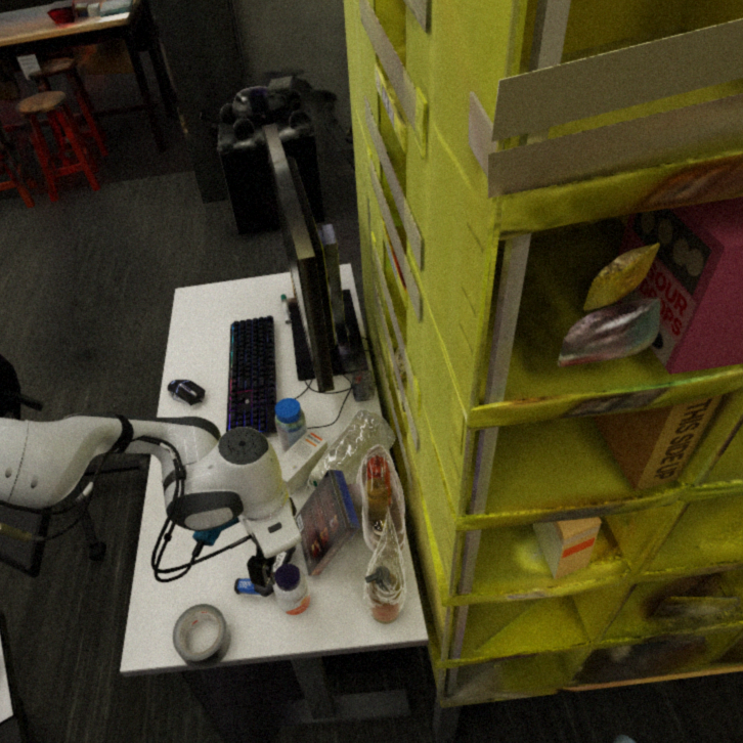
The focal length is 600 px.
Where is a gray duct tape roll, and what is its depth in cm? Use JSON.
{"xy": [198, 663], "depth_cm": 110.1}
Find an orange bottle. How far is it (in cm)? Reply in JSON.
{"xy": [390, 598], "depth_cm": 104.2}
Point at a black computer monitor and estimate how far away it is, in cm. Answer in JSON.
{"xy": [319, 335], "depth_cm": 129.4}
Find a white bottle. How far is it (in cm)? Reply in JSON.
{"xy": [293, 602], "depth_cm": 112.6}
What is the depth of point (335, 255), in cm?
147.3
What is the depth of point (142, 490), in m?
2.325
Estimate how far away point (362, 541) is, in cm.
126.1
